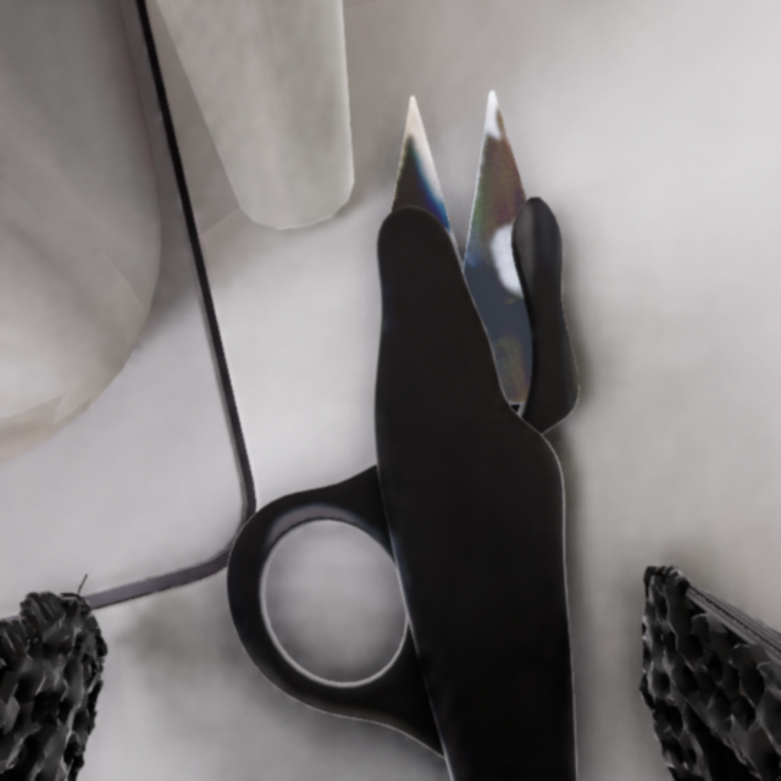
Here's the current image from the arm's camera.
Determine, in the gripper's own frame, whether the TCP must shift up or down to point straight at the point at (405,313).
For pointing at the point at (405,313), the required vertical shift in gripper coordinates is up.
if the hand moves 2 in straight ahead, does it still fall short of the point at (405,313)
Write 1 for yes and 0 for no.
0
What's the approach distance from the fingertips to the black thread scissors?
Around 0.5 in to go.
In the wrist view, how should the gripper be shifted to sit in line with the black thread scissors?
The offset is 0.4 in to the right and 0.8 in up.
